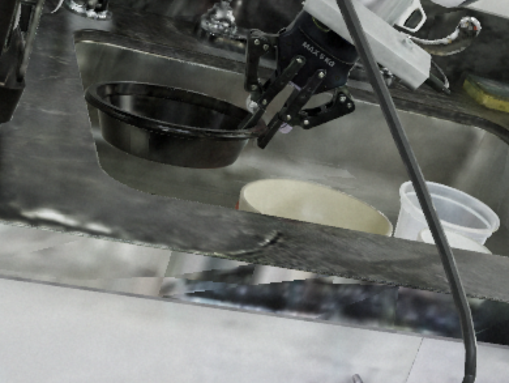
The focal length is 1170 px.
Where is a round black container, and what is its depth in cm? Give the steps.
Location: (206, 120)
Edges: (98, 111), (247, 141)
Size in the image = √((247 - 98)² + (141 - 111)²) = 152 px
Actual size ≈ 14.6 cm
Depth = focal length × actual size / size in the image = 1170 × 14.6 / 152 = 112.4 cm
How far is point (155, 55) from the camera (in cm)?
126.3
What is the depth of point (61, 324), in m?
0.829
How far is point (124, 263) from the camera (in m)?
0.812
